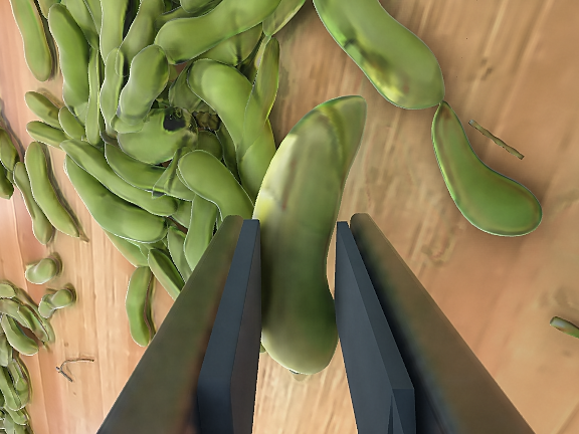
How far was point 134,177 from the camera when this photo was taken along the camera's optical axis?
0.472 feet

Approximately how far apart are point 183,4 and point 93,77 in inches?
2.46

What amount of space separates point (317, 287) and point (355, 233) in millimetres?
14

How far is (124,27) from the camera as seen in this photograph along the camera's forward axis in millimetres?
128

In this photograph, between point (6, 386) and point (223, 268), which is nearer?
point (223, 268)

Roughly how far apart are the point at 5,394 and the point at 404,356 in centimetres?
42.3

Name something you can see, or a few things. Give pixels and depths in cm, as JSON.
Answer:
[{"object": "green edamame pod", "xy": [404, 74], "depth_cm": 9.2}]

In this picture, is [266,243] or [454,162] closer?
[266,243]

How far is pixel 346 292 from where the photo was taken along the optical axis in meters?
0.063

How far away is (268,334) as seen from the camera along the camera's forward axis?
7.5 cm

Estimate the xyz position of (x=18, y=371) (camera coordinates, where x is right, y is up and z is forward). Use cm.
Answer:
(-24.1, -13.7, 33.9)

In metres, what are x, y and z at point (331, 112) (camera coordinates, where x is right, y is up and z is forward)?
(0.008, 0.021, 0.078)

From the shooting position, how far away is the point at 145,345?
0.664 feet

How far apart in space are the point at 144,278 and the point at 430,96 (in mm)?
151

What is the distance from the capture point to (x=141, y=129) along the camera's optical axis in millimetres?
139

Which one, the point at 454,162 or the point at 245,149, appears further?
the point at 245,149

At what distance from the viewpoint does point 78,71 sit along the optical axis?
0.151 m

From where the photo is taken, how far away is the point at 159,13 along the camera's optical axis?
0.117 meters
